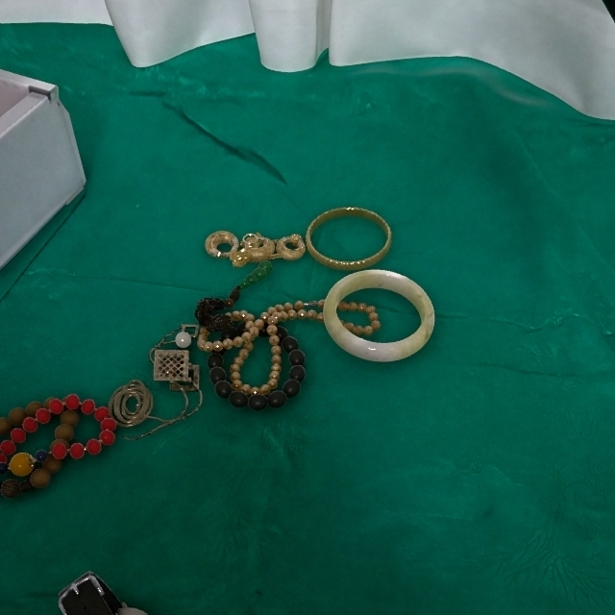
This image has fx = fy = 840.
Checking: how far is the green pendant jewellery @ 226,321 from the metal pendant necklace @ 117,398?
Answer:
about 92 mm
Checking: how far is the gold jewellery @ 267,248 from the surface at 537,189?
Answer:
about 221 mm
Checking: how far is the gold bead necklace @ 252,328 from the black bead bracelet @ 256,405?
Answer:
about 62 mm
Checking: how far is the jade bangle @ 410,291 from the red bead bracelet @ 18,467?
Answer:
about 295 mm
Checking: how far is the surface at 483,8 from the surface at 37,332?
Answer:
about 514 mm
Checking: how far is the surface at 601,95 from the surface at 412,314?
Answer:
about 297 mm
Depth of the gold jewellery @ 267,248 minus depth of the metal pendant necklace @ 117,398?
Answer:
about 90 mm
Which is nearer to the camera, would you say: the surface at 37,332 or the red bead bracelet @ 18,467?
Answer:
the red bead bracelet @ 18,467
